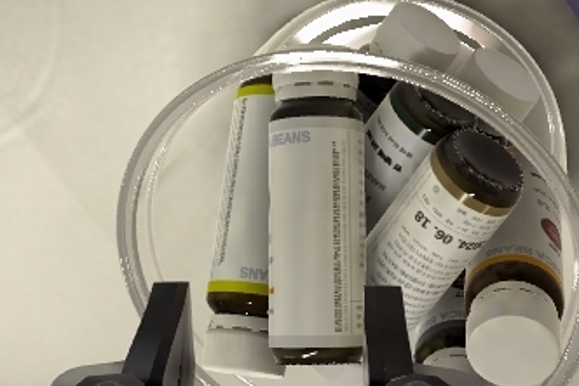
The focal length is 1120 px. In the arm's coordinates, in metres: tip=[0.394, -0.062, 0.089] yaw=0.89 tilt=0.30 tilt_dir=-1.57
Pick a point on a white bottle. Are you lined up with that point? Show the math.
White bottle: pixel (321, 317)
Spot straight below the gripper: (370, 133)
Error right in the image ≈ -0.003 m
Error up in the image ≈ -0.028 m
Image right, in the arm's axes = (cos(yaw), sin(yaw)) = (cos(0.89), sin(0.89)) = (0.629, 0.777)
Image up, in the arm's axes = (-sin(yaw), cos(yaw)) = (-0.777, 0.629)
Move = error right × image right + error up × image up = -0.003 × (0.629, 0.777) + (-0.028) × (-0.777, 0.629) = (0.020, -0.020) m
Goal = tip + move = (0.394, -0.062) + (0.020, -0.020) = (0.414, -0.082) m
Length of the move = √(0.020² + (-0.020)²) = 0.028 m
Lined up (within 0.02 m)? 0.028 ≥ 0.02, so no
